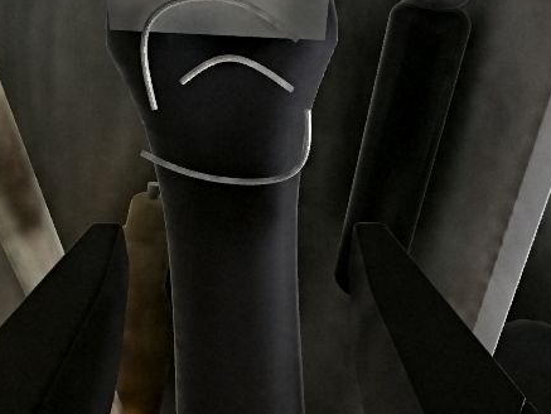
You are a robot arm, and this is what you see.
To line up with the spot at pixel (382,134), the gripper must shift right.
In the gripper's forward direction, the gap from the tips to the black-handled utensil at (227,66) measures 11 mm.
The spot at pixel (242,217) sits 6 mm from the gripper's fingertips.
